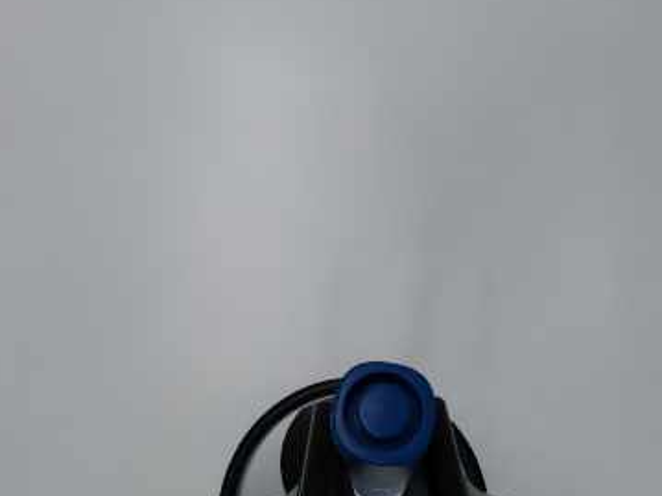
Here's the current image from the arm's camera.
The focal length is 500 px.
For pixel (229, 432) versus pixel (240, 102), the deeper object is pixel (240, 102).
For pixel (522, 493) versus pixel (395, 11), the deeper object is pixel (395, 11).
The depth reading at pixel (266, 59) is 314 millimeters.
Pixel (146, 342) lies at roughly 279 millimeters from the camera.
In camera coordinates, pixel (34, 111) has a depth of 314 millimeters.
